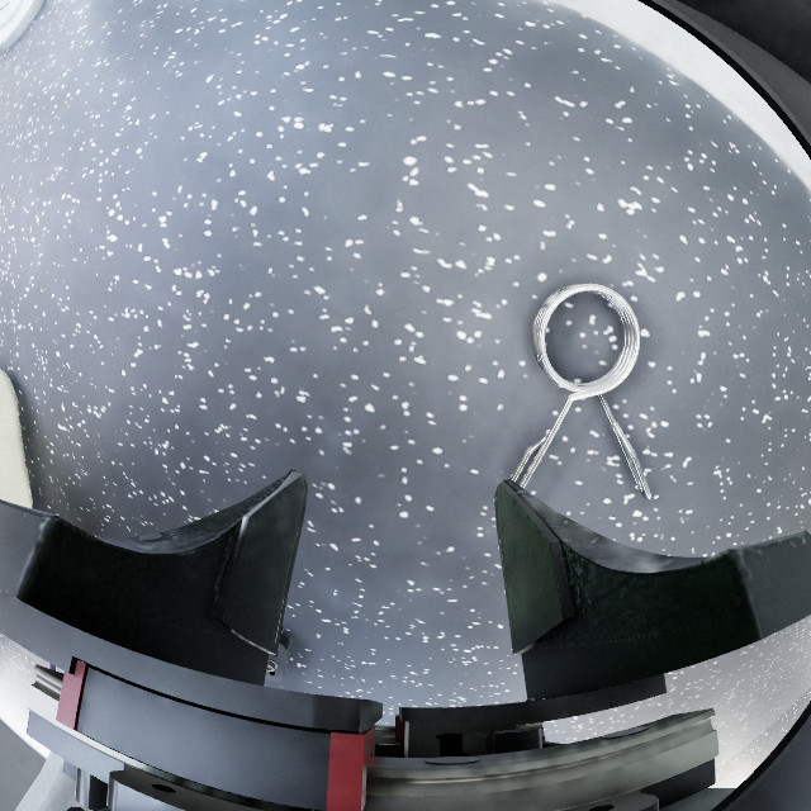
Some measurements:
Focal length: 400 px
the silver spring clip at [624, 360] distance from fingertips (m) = 0.14
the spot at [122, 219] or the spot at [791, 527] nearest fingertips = spot at [122, 219]
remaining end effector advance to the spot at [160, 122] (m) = 0.17
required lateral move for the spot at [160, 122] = left
